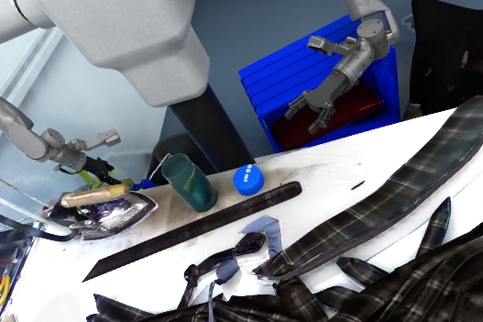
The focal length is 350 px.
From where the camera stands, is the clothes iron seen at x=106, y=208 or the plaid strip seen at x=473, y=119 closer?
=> the plaid strip
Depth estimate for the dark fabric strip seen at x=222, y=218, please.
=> 82.3 centimetres
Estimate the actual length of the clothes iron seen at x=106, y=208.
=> 27.2 centimetres
